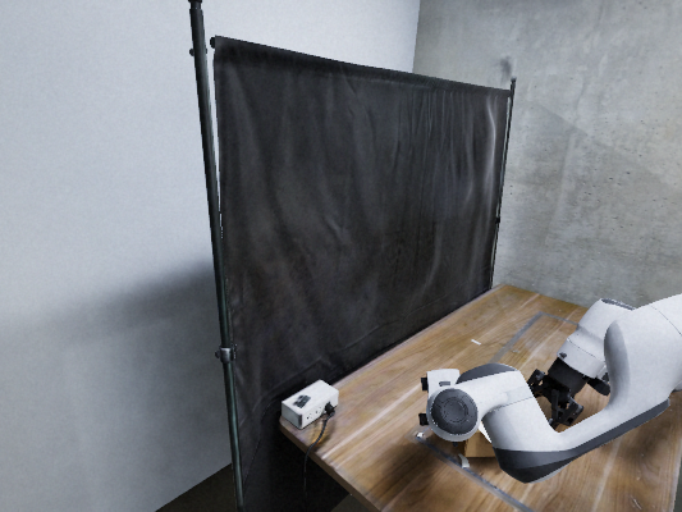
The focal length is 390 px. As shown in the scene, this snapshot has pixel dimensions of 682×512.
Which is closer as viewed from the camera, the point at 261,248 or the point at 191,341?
the point at 261,248

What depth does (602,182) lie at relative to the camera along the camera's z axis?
66.36 inches

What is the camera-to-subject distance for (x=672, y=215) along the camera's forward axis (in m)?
1.560

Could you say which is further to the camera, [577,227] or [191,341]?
[577,227]

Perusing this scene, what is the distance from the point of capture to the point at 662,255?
1.601 m

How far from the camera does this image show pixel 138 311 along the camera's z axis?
1.321m

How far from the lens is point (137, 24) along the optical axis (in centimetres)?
110.3

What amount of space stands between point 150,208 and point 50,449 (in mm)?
866

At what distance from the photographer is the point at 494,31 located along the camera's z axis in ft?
6.062

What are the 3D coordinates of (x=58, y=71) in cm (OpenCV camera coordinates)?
(-76.4, -49.9, 98.8)

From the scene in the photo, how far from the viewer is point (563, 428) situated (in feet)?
3.392

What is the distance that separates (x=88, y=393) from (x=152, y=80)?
1063 mm

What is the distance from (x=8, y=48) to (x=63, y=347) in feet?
2.794

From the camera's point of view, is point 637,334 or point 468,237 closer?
point 637,334

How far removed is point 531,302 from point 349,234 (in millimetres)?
1185

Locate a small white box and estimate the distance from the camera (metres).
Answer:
(321, 403), 0.977 metres

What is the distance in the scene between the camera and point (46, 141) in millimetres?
1006

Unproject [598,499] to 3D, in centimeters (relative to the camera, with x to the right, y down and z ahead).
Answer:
(52.9, 50.4, 83.6)
